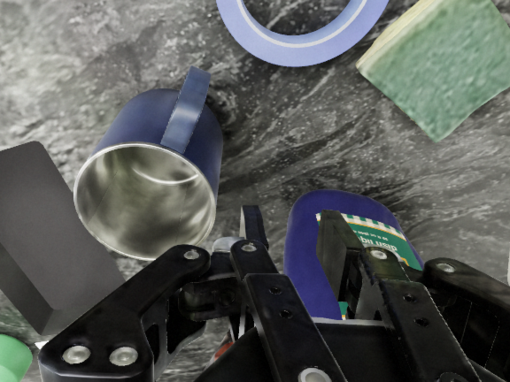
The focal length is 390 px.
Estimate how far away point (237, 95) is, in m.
0.296
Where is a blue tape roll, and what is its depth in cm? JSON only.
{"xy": [308, 43], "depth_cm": 24.8}
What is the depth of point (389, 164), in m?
0.317
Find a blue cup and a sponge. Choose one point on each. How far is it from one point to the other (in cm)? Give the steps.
Blue cup: pixel (150, 139), depth ~ 22.3 cm
Sponge: pixel (467, 48), depth ~ 25.0 cm
Offset in the image plane ~ 20.6 cm
Depth offset = 25.0 - 22.3 = 2.7 cm
Total distance = sqrt(offset in the image plane**2 + depth offset**2) = sqrt(20.6**2 + 2.7**2) = 20.8 cm
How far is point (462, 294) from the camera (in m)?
0.112
